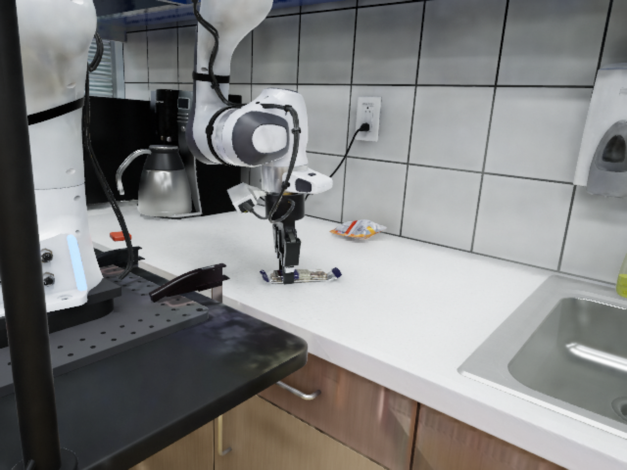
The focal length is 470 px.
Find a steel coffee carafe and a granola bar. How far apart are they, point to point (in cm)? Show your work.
Steel coffee carafe: pixel (163, 180), depth ≈ 131.6 cm
Granola bar: pixel (305, 276), depth ≈ 90.4 cm
Gap in the image plane ≈ 47.1 cm
Depth gap = 131.6 - 90.4 = 41.2 cm
Distance = √(gap in the image plane² + depth gap²) = √(47.1² + 41.2²) = 62.6 cm
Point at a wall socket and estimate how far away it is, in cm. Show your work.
Pixel: (368, 110)
Edges: (366, 140), (370, 96)
Size in pixels = √((370 - 366)² + (140 - 96)²) = 44 px
Actual size ≈ 12.1 cm
Distance from the camera = focal length × actual size / size in pixels = 470 × 12.1 / 44 = 129.2 cm
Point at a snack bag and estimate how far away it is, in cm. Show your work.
Pixel: (365, 227)
Edges: (333, 229), (383, 229)
Size in pixels = 383 - 333 = 50 px
Actual size ≈ 14.0 cm
Distance from the camera = focal length × actual size / size in pixels = 470 × 14.0 / 50 = 131.6 cm
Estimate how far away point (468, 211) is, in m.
1.165
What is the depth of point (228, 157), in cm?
76.0
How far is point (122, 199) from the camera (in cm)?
147.7
